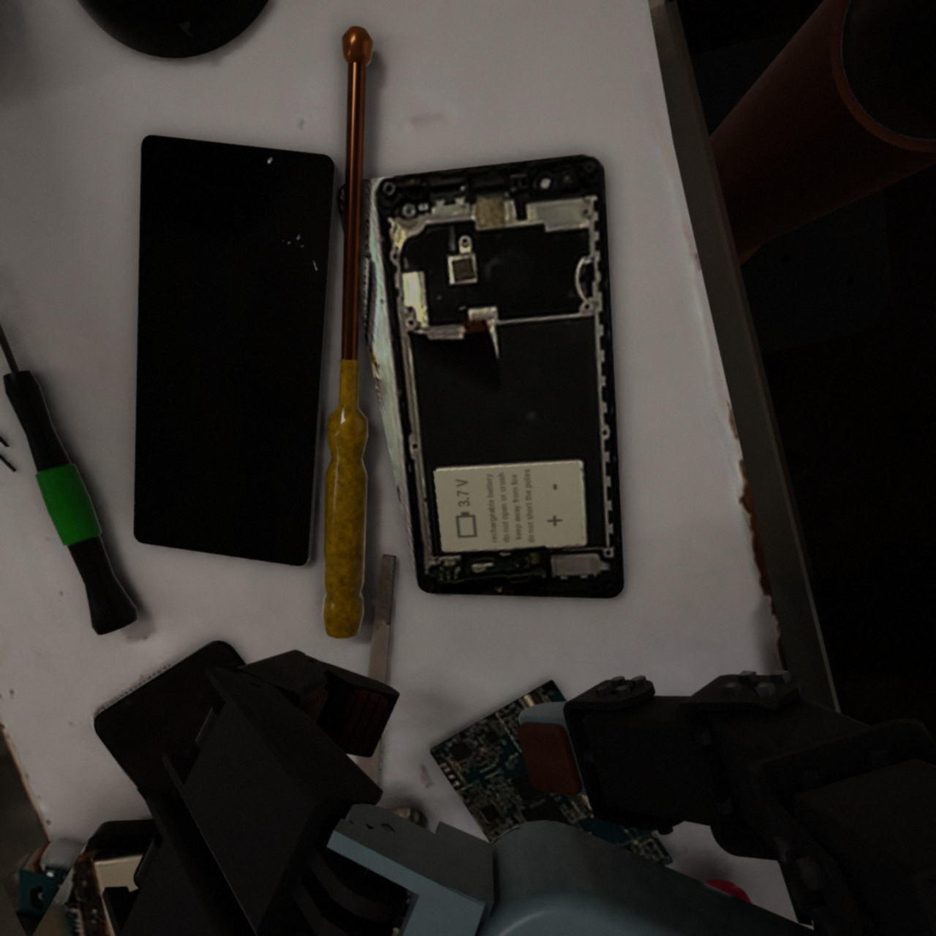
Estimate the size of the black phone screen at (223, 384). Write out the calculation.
Physical size ~ 14.9 cm
Opposite edges: (212, 553), (240, 144)
Size in the image = sqrt((240 - 212)**2 + (553 - 144)**2) = 410 px
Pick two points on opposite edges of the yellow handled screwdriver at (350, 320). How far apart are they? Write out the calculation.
Physical size ~ 20.7 cm
Opposite edges: (342, 638), (358, 26)
Size in the image = sqrt((358 - 342)**2 + (638 - 26)**2) = 612 px
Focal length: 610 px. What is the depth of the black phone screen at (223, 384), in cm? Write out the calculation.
Depth = focal length * physical size / size in the image = 610 * 14.9 / 410 = 22.2 cm
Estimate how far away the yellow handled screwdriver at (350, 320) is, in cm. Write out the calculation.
Depth = focal length * physical size / size in the image = 610 * 20.7 / 612 = 20.6 cm
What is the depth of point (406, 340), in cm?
21.7
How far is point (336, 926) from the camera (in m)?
0.083
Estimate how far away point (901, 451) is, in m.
1.280
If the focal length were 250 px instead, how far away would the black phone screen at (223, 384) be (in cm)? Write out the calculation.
Depth = focal length * physical size / size in the image = 250 * 14.9 / 410 = 9.1 cm
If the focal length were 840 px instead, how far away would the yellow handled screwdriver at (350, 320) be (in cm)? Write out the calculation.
Depth = focal length * physical size / size in the image = 840 * 20.7 / 612 = 28.4 cm
